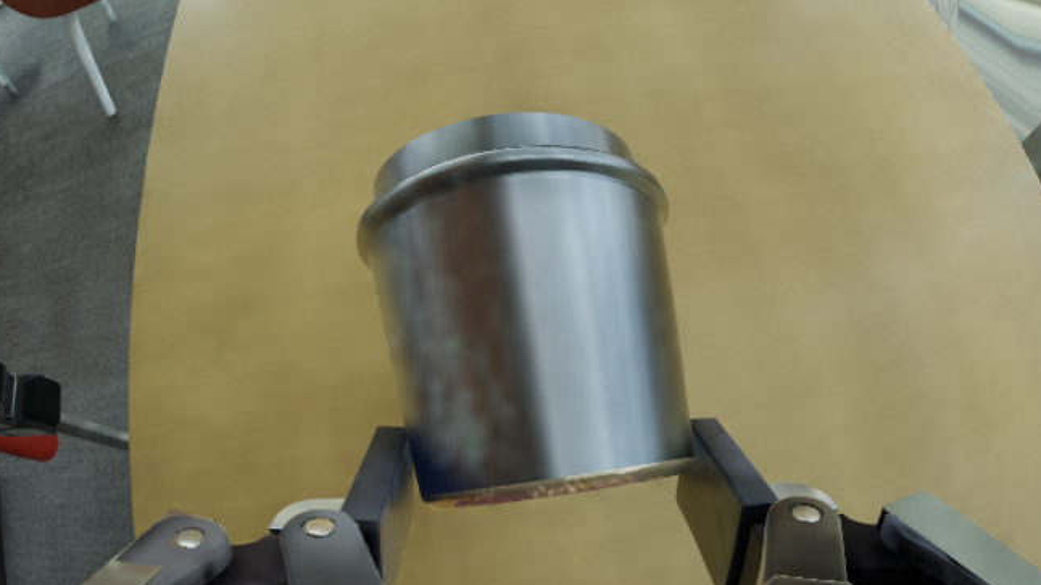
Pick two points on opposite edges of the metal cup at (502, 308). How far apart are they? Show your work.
Actual size ≈ 5.9 cm
Edges: (382, 323), (671, 287)
Size in the image = √((671 − 382)² + (323 − 287)²) = 291 px
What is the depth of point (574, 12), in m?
0.279
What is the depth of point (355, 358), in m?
0.217
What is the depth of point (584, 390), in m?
0.100
